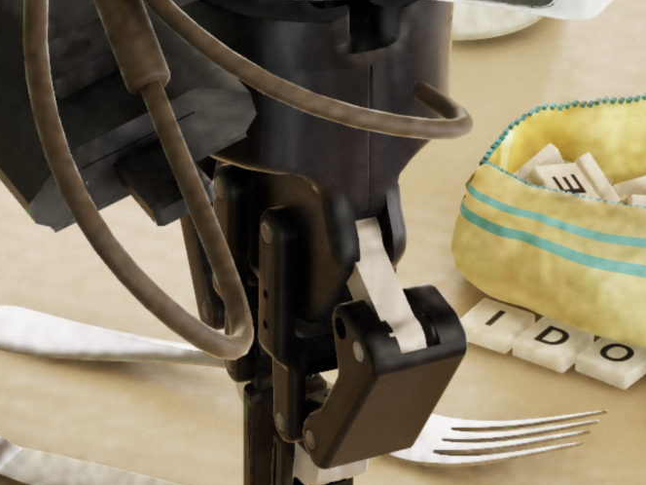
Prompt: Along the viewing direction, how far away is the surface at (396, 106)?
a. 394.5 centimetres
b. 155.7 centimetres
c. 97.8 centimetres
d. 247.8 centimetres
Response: c

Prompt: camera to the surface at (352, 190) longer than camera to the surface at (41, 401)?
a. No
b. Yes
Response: a

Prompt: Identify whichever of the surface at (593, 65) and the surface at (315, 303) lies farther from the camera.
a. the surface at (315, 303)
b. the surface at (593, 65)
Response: b

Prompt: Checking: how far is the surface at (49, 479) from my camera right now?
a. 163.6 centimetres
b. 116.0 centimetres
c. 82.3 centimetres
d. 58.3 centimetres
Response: b

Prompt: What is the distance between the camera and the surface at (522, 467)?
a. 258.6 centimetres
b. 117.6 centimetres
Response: b

